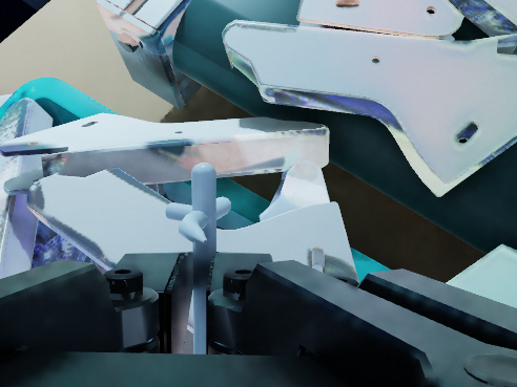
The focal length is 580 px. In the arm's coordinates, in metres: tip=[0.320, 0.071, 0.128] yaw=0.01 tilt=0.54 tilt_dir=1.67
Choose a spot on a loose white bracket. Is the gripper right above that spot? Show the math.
Loose white bracket: at (450, 109)
Where the gripper would land: (221, 310)
Gap right in the picture ≈ 0.094 m
Gap up in the picture ≈ 0.083 m
Picture right, in the arm's axes = (cos(yaw), sin(yaw)) = (cos(0.01), sin(0.01)) = (1.000, 0.010)
Picture up, in the arm's axes = (-sin(yaw), cos(yaw)) = (-0.010, 1.000)
Move = gap right × picture right + gap up × picture up = 0.094 × (1.000, 0.010) + 0.083 × (-0.010, 1.000) = (0.093, 0.084) m
Target = tip + move = (0.320, 0.071) + (0.093, 0.084) = (0.413, 0.155) m
Length of the move = √(0.093² + 0.084²) = 0.125 m
Lined up (within 0.02 m)? 0.125 ≥ 0.02, so no
